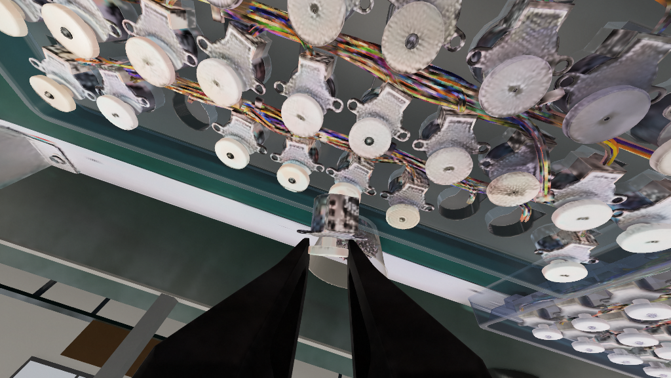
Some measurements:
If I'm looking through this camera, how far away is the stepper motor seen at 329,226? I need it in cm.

The stepper motor seen at 329,226 sits about 8.9 cm away.

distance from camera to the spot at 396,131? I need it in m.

It's about 0.108 m away.

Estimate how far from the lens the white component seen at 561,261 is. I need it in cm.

I'd say 14.3 cm.

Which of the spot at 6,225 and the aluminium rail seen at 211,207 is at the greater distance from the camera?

The spot at 6,225 is farther.

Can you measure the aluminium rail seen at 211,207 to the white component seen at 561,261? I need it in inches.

My estimate is 12.6 in.

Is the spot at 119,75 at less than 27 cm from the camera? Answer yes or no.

Yes.

